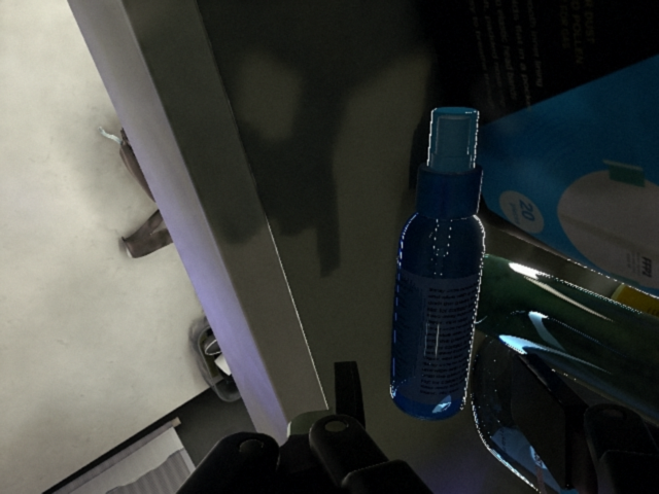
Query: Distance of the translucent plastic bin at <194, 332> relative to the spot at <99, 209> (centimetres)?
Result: 22.4cm
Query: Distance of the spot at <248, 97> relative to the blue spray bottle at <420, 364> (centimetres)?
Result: 12.0cm
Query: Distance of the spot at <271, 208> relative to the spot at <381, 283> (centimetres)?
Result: 6.5cm
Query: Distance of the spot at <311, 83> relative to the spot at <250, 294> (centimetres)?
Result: 7.2cm
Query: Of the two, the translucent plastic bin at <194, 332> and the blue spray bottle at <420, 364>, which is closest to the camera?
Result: the blue spray bottle
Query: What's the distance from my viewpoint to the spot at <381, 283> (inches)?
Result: 8.5in
